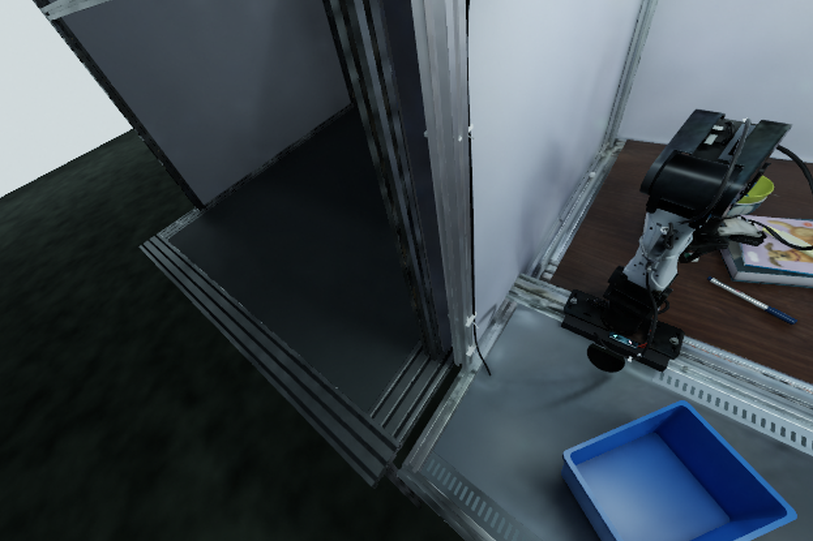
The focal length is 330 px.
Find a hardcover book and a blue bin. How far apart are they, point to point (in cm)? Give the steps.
Hardcover book: pixel (731, 265), depth ≈ 72.2 cm
Blue bin: pixel (644, 493), depth ≈ 51.6 cm
Offset across the image ≈ 49.9 cm
Depth offset = 72.2 − 51.6 = 20.6 cm
Distance = √(offset across the image² + depth offset²) = √(49.9² + 20.6²) = 54.0 cm
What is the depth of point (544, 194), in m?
0.784
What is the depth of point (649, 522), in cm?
49.4
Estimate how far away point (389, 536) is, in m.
1.126
